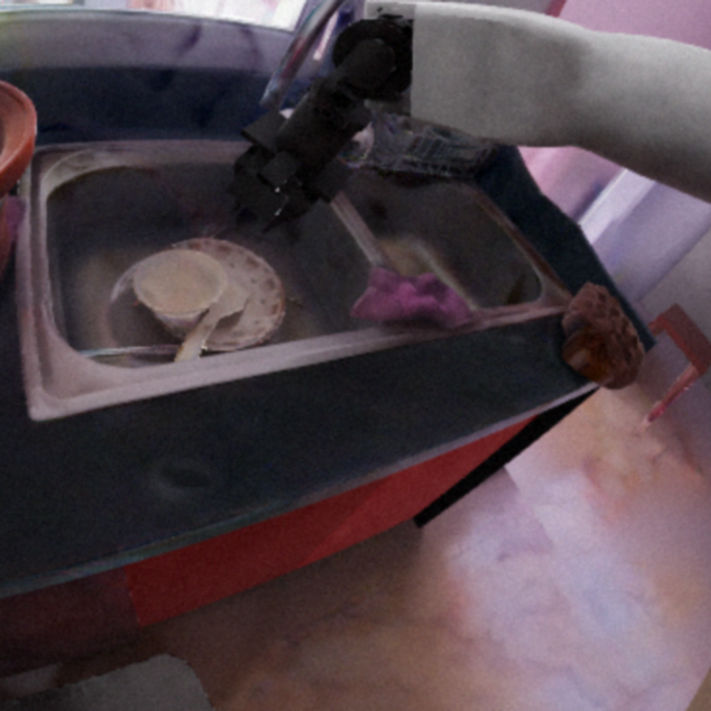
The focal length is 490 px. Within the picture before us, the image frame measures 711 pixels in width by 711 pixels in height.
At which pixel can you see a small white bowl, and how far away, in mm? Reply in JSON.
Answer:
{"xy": [183, 283], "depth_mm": 619}

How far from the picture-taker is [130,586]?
1.763 feet

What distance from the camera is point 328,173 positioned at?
0.432 metres

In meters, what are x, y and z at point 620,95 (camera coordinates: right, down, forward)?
(0.154, -0.156, 0.234)

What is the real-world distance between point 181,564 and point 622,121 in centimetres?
63.6

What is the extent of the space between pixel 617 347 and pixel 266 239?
566 millimetres

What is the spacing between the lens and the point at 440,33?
27.4 centimetres

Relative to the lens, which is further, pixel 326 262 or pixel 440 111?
pixel 326 262

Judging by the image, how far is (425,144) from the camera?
81.7cm

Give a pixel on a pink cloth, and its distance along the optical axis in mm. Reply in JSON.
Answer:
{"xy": [403, 301], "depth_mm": 565}

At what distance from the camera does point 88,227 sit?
2.070 ft

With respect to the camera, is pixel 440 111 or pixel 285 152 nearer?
pixel 440 111

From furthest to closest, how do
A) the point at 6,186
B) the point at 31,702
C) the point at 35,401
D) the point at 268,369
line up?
the point at 31,702, the point at 268,369, the point at 35,401, the point at 6,186

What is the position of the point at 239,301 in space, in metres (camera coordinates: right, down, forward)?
(-0.155, -0.072, 0.642)

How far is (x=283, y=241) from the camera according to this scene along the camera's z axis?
0.789 m

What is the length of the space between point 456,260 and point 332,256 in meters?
0.322

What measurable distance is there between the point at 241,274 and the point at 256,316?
81 mm

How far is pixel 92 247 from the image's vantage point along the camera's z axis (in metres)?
0.638

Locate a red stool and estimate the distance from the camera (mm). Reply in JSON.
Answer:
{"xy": [688, 338], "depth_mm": 1729}

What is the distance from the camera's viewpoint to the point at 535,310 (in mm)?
701
